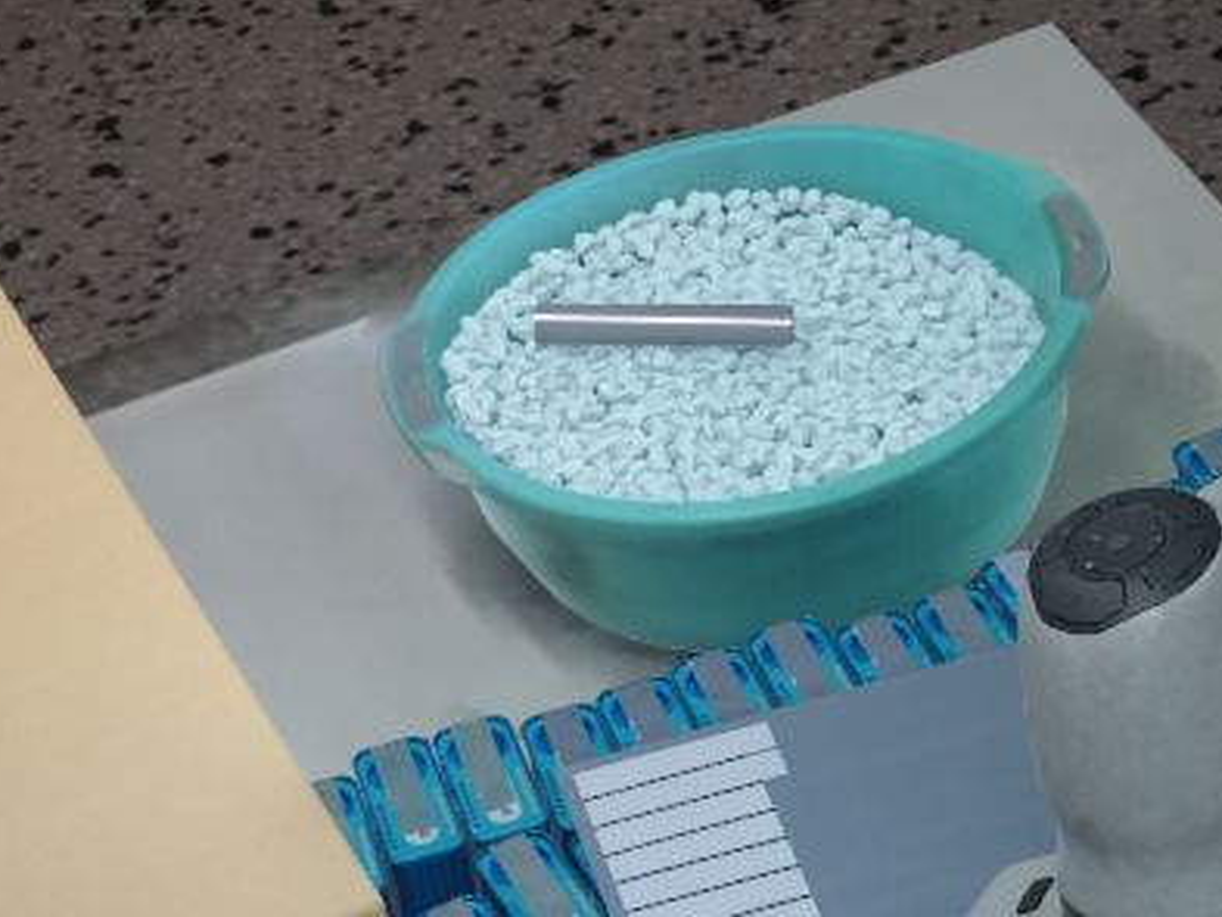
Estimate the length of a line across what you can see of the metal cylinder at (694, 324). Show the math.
True span ≈ 11.9 cm
Edge pixels: (534, 324), (795, 324)
Apparent span = 795 − 534 = 261 px
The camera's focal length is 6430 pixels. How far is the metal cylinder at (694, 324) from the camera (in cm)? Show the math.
Distance from the camera = focal length × true span ÷ apparent span = 6430 × 11.9 ÷ 261 = 293.2 cm
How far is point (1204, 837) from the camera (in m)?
2.193
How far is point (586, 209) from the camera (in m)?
3.029
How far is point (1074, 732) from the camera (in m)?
2.182
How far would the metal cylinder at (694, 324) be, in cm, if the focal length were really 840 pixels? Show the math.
Distance from the camera = focal length × true span ÷ apparent span = 840 × 11.9 ÷ 261 = 38.3 cm
